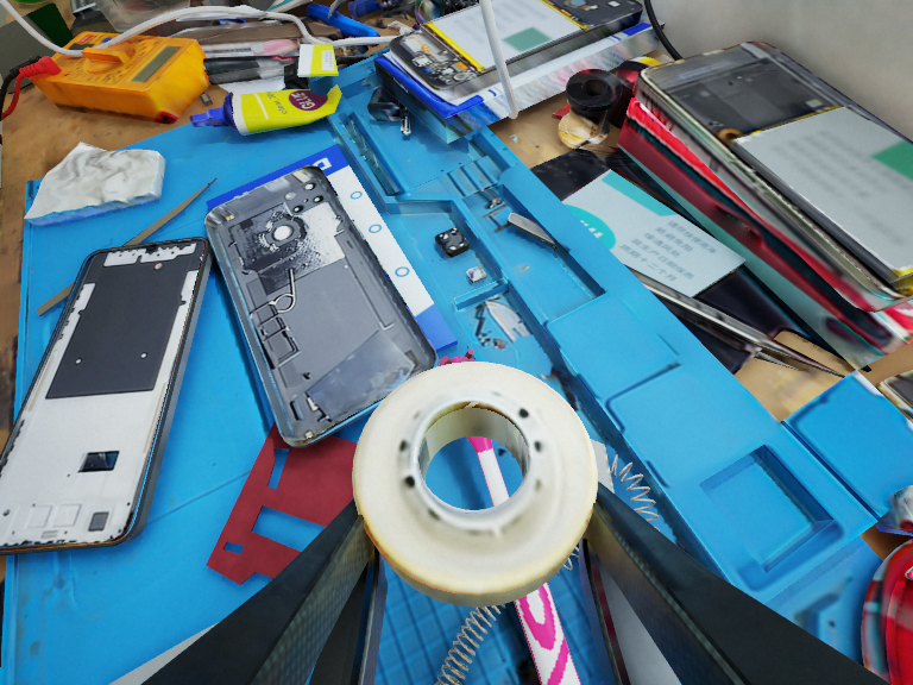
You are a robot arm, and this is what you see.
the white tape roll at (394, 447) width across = 52 millimetres.
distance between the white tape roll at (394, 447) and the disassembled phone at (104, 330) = 215 millimetres.
